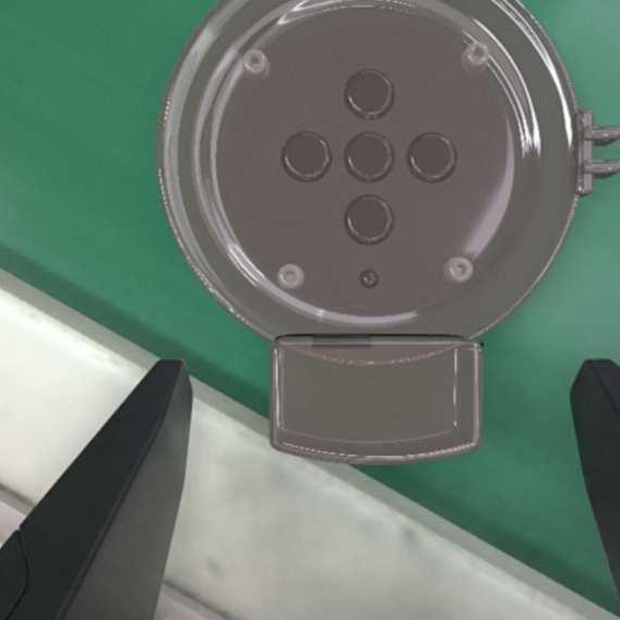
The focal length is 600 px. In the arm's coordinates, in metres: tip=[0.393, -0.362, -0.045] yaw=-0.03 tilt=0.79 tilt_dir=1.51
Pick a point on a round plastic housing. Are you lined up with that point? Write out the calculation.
Round plastic housing: pixel (400, 107)
Going straight down, the gripper lands at: (376, 373)
Error right in the picture ≈ 0.007 m
Error up in the picture ≈ 0.056 m
Picture right, in the arm's axes = (cos(yaw), sin(yaw)) = (cos(-0.03), sin(-0.03)) = (1.000, -0.030)
Picture up, in the arm's axes = (-sin(yaw), cos(yaw)) = (0.030, 1.000)
Move = error right × picture right + error up × picture up = 0.007 × (1.000, -0.030) + 0.056 × (0.030, 1.000) = (0.009, 0.056) m
Target = tip + move = (0.393, -0.362) + (0.009, 0.056) = (0.402, -0.306) m
Length of the move = √(0.009² + 0.056²) = 0.057 m
Lined up (within 0.02 m)? 0.057 ≥ 0.02, so no
